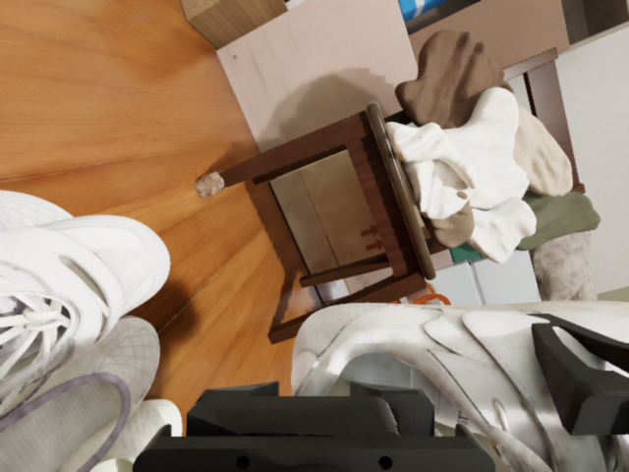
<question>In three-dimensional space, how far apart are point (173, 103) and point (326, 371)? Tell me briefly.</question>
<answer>It's about 79.3cm.</answer>
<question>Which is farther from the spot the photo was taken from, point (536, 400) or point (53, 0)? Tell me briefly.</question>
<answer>Point (53, 0) is farther.</answer>
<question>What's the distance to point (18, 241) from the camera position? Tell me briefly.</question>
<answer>Approximately 22.3cm.</answer>
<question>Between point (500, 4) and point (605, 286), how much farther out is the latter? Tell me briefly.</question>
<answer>The gap is 58.4cm.</answer>
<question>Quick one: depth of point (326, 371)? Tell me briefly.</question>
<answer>16.6cm, roughly.</answer>
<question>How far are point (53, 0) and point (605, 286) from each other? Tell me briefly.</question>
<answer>Somewhere around 216.1cm.</answer>
